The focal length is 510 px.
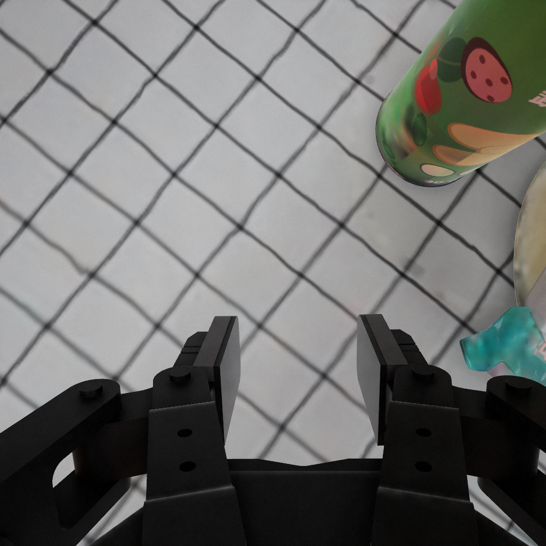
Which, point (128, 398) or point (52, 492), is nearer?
point (52, 492)

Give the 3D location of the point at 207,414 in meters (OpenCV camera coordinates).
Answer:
(-0.012, 0.025, 0.091)

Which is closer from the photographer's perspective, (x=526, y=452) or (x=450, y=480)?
(x=450, y=480)

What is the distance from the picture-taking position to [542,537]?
3.78 inches

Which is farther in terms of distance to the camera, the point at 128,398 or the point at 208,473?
the point at 128,398

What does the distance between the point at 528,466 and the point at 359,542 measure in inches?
2.14

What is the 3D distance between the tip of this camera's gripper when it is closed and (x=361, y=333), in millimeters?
20

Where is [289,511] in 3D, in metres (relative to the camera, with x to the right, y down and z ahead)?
(0.002, 0.035, 0.076)

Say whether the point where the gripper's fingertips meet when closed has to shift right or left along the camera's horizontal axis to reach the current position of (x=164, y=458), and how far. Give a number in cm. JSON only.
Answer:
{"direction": "left", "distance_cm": 2.4}

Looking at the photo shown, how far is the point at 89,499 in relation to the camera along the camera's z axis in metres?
0.106

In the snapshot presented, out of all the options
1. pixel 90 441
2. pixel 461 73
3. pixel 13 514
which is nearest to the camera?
pixel 13 514

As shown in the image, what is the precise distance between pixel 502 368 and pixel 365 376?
168mm

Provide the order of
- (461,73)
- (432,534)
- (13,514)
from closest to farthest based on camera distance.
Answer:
(432,534) < (13,514) < (461,73)

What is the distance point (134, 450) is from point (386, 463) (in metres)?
0.059

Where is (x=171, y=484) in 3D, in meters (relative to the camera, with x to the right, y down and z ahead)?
(-0.014, 0.030, 0.073)

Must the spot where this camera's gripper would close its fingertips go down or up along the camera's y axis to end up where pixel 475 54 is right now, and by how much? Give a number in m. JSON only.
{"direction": "up", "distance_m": 0.105}

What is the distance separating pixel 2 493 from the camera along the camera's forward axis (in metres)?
0.083

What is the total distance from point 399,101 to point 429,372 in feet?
0.644

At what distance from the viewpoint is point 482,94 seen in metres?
0.199

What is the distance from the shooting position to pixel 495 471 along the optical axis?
0.107 m

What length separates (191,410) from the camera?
9.2 centimetres

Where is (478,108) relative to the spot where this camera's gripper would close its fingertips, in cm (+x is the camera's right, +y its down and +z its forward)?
(7.5, -9.0, 5.3)

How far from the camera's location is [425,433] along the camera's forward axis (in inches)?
3.36

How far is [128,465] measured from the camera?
11.1 centimetres

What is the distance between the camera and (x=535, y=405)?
0.100m

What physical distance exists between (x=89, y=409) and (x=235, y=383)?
55 millimetres

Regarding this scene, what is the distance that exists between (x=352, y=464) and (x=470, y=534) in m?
0.029
